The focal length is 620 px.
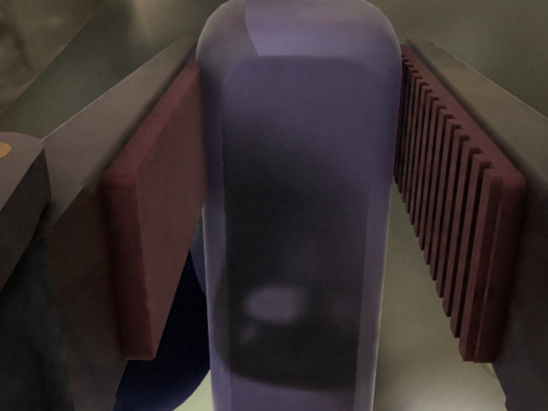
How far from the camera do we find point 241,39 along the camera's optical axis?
9.7 cm

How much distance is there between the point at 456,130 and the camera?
7.0 cm

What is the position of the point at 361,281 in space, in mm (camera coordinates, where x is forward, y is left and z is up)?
(113, -16, -14)

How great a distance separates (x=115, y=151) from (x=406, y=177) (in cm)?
5.4

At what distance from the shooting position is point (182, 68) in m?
0.099

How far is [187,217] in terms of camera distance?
8.7cm

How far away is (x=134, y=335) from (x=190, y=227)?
27 millimetres

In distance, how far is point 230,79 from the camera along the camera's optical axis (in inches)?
3.86

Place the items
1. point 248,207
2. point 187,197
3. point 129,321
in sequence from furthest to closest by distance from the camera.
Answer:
point 248,207 > point 187,197 > point 129,321

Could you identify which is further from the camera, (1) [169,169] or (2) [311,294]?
(2) [311,294]

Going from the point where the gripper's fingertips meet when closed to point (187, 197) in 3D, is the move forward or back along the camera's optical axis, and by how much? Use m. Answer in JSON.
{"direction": "back", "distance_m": 0.036}

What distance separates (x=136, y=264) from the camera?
61 mm

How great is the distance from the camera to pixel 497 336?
64 mm

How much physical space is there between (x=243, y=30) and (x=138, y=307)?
0.168ft

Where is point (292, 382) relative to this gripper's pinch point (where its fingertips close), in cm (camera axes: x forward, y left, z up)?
(0.0, 0.2, -5.6)

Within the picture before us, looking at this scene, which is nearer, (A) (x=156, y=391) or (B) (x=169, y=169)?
(B) (x=169, y=169)

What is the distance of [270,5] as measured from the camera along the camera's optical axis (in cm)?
10.7

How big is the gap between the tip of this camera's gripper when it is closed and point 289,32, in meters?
0.027

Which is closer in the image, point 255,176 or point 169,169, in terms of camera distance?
point 169,169

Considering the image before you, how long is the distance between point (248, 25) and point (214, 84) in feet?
0.035

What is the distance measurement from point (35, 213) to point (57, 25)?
0.238 ft

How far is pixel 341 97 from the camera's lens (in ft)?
0.324

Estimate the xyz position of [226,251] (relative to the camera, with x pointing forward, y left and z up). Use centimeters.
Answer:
(11.1, 0.8, -0.8)

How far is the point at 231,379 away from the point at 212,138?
0.050m

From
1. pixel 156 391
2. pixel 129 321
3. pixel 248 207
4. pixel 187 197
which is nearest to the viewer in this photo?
pixel 129 321

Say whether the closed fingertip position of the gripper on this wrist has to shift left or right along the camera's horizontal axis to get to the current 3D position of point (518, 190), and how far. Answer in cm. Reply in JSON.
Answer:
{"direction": "right", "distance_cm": 1.7}

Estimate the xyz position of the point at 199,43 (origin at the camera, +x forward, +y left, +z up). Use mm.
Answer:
(103, 12, 27)
